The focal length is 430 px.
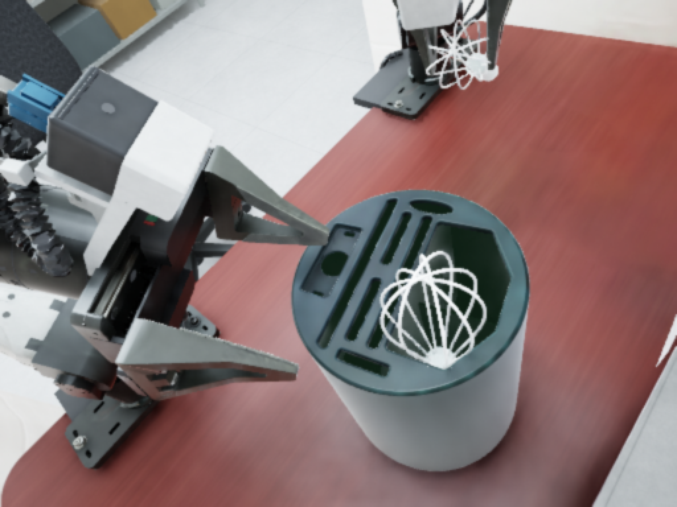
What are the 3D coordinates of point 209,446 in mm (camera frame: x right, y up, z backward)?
(-139, -208, -458)

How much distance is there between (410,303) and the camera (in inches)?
10.77

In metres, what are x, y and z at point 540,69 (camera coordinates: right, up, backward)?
(0.312, 0.285, -0.660)

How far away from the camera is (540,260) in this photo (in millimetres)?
480

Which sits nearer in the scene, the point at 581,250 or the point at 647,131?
the point at 581,250

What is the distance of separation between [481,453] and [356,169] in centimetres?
41.6

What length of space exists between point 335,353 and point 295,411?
0.237 metres

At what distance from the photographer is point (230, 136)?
2066 millimetres

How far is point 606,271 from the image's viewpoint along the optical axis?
1.489 ft

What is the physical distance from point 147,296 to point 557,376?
1.234 ft

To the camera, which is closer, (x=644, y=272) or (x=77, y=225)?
(x=77, y=225)

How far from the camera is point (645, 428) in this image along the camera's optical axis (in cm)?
98.2

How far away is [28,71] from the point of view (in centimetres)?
114.9

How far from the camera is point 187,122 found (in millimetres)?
155

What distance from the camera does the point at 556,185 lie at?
0.532 m

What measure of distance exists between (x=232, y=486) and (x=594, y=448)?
34.1 cm
